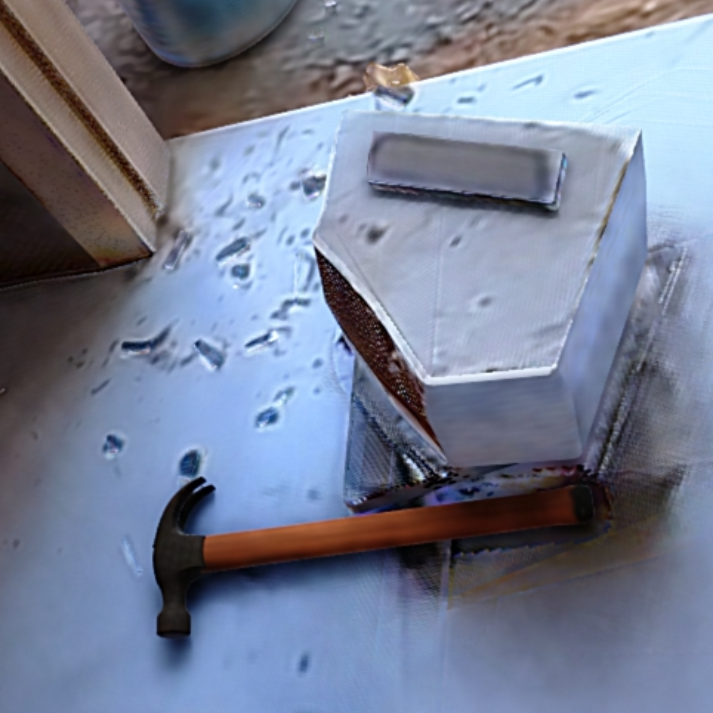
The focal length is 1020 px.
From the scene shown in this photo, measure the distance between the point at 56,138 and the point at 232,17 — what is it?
0.914 ft

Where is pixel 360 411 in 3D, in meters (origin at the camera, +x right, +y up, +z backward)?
(0.003, -0.037, -0.660)

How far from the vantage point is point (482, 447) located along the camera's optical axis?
0.591m

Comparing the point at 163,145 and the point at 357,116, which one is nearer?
the point at 357,116

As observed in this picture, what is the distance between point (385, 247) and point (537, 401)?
0.384 feet

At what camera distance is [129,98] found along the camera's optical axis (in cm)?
78.4

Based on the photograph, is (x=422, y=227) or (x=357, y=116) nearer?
(x=422, y=227)

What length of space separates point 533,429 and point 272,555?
0.187 m

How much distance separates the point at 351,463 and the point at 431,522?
0.066 metres

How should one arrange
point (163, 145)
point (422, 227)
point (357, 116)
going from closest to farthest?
point (422, 227) → point (357, 116) → point (163, 145)

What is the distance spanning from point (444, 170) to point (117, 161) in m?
0.299

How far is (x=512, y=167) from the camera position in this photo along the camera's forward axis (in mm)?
553

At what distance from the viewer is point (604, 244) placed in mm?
529

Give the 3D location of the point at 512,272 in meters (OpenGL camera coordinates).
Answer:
(0.080, 0.042, -0.531)

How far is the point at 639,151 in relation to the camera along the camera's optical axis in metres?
0.553

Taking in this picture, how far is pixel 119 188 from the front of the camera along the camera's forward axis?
0.761m

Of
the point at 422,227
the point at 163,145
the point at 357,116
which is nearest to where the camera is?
the point at 422,227

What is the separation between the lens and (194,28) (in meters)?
0.902

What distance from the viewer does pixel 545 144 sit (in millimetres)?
561

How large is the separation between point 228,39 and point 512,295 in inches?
19.73

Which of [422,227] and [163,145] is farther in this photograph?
[163,145]

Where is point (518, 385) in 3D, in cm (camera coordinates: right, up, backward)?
(8.2, -1.5, -51.5)

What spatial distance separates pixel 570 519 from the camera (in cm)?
59.8
